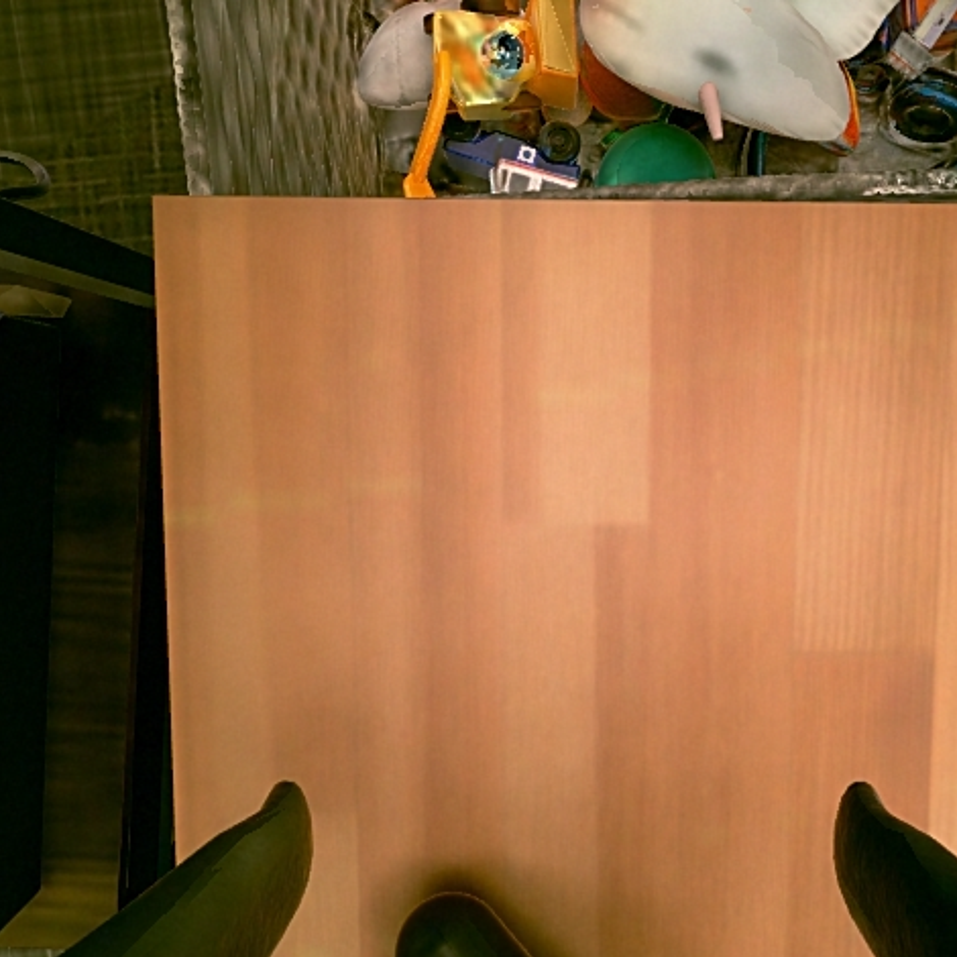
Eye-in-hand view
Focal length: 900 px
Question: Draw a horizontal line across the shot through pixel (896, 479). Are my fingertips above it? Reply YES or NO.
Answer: NO

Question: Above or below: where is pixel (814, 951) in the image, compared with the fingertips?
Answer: below

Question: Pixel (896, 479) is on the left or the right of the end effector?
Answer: right

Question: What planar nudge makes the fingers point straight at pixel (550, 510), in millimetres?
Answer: 2 mm left, 28 mm up

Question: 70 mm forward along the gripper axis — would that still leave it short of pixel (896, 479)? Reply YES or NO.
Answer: YES

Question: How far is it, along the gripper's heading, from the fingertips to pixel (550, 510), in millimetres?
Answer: 127 mm

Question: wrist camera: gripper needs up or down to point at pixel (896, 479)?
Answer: up

